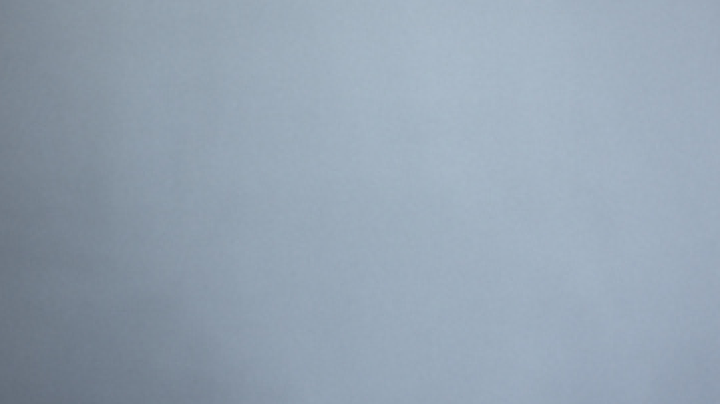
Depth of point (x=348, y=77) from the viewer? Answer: 6.5 cm
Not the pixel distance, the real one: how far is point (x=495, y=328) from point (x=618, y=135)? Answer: 1.2 cm
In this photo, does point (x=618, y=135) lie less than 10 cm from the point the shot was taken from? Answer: yes
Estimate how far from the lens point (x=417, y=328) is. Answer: 6.1 cm
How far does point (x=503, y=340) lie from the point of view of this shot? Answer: 6.1 cm
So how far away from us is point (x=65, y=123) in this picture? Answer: 6.7 cm
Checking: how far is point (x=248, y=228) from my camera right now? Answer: 6.3 cm
